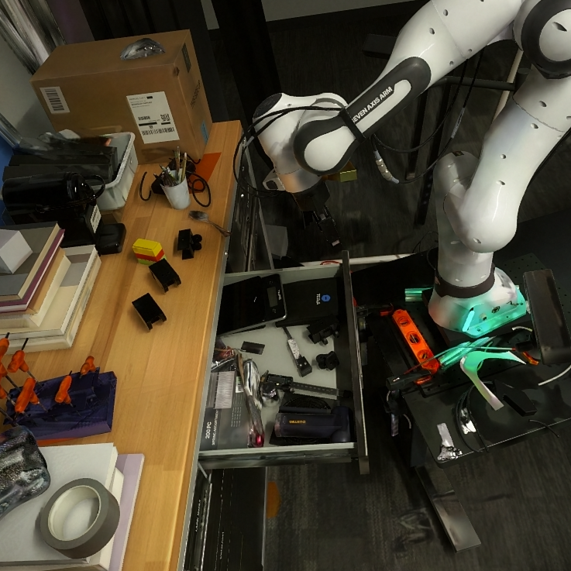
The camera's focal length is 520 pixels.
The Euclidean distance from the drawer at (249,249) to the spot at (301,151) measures 0.82 m.
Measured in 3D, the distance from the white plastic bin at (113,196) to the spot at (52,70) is 0.44 m.
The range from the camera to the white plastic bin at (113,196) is 1.38 m.
